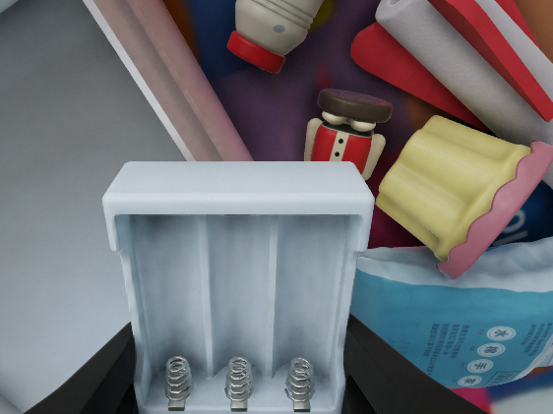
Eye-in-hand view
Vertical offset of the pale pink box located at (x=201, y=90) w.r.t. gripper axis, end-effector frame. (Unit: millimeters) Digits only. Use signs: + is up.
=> 45
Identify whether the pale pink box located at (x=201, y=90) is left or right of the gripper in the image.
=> left
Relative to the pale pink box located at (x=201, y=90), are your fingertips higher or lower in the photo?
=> lower
